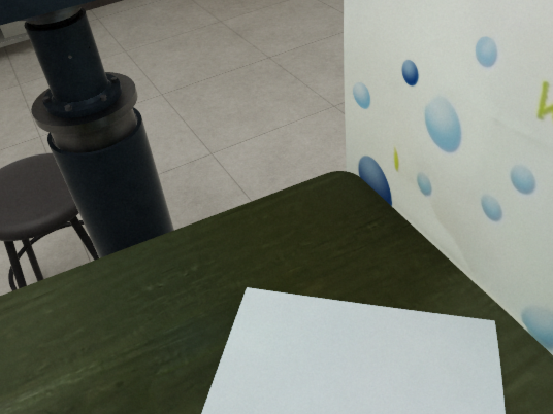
nearer of the point at (x=457, y=411) and the stool @ (x=27, y=182): the point at (x=457, y=411)
nearer of the point at (x=310, y=311) and the white blank paper sheet @ (x=379, y=402): the white blank paper sheet @ (x=379, y=402)
nearer of the point at (x=527, y=383) and the point at (x=445, y=300): the point at (x=527, y=383)
3D distance between the stool @ (x=27, y=182) and the white blank paper sheet @ (x=379, y=402): 112.6 cm
the point at (x=386, y=342) range from camera: 59.6 cm
depth at the point at (x=362, y=389): 55.5 cm
the point at (x=228, y=373) z-depth: 58.0 cm
